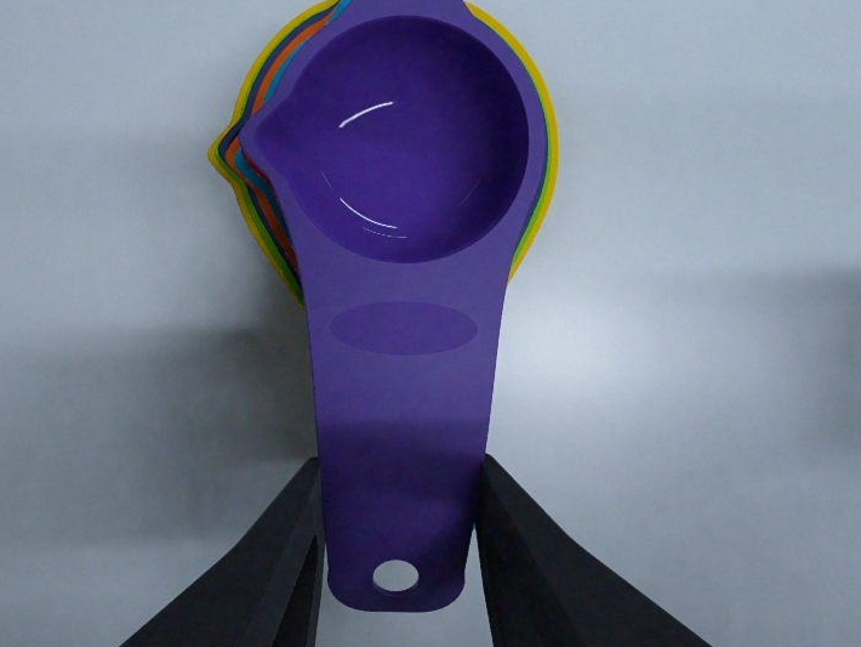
Sideways and up-down adjustment to point the claw at the yellow measuring cup at 212,160? [centimetres] Digits only. Use signs: + is left and up.
Answer: [4.6, 6.0]
How far to go forward till I'm level with the yellow measuring cup at 212,160? [centimetres] Digits only.
Answer: 4.6
to point at the dark blue measuring cup at 272,56 how must the gripper move in left right and up down
[centimetres] Digits only. Positive means left and up.
Answer: [3.0, 8.3]
Would the gripper still be short of the dark blue measuring cup at 272,56 after advancing 3.5 centimeters in the direction it points? Answer yes or no.
Answer: Yes.
